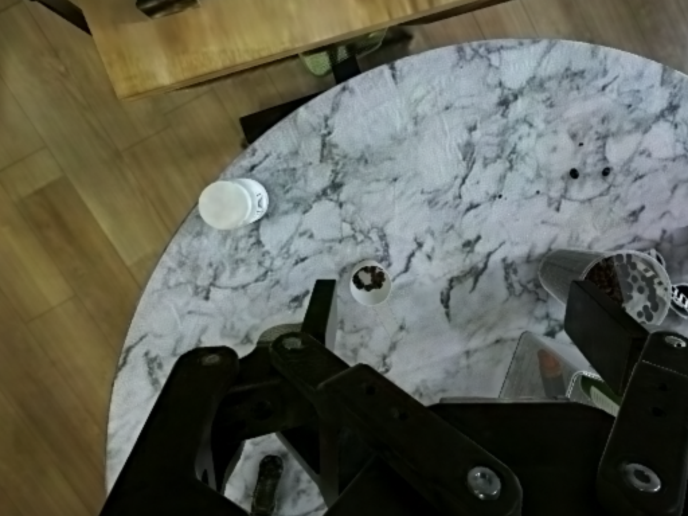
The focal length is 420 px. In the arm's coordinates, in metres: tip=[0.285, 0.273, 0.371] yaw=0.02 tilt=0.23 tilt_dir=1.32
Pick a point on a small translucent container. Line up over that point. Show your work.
Small translucent container: at (366, 292)
Spot straight below the gripper: (375, 216)
Gap right in the image ≈ -0.011 m
Gap up in the image ≈ -0.094 m
Image right, in the arm's axes = (cos(yaw), sin(yaw)) = (cos(0.02), sin(0.02)) = (1.000, 0.020)
Image up, in the arm's axes = (-sin(yaw), cos(yaw)) = (-0.020, 1.000)
Move = gap right × image right + gap up × image up = -0.011 × (1.000, 0.020) + (-0.094) × (-0.020, 1.000) = (-0.009, -0.094) m
Goal = tip + move = (0.285, 0.273) + (-0.009, -0.094) = (0.276, 0.179) m
Length of the move = √((-0.009)² + (-0.094)²) = 0.094 m
Lined up to begin with (within 0.02 m)? 0.094 ≥ 0.02, so no
